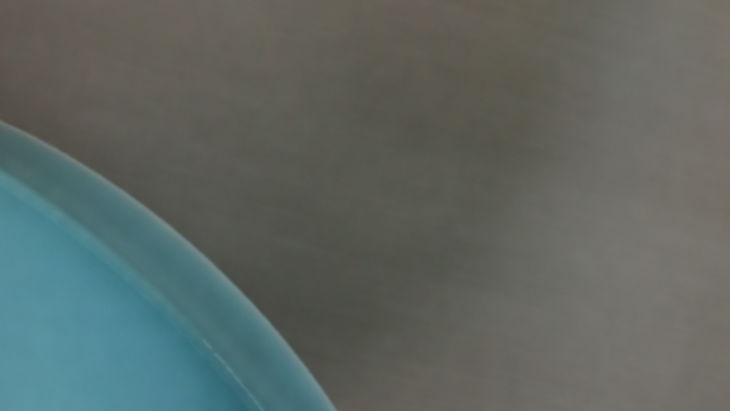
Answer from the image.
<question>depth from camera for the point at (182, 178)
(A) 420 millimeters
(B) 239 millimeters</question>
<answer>(B)</answer>
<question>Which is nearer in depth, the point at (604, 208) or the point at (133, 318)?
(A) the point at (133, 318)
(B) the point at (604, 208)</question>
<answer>(A)</answer>
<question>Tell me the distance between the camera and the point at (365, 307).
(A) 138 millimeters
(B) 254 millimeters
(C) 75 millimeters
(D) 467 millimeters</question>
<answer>(B)</answer>
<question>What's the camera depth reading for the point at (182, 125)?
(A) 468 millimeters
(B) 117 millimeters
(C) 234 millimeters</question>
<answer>(C)</answer>
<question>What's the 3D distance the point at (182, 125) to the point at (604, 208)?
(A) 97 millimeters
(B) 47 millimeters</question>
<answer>(A)</answer>
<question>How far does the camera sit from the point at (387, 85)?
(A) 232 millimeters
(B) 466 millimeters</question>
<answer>(A)</answer>
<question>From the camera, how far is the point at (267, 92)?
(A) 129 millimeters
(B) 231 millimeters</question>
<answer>(B)</answer>
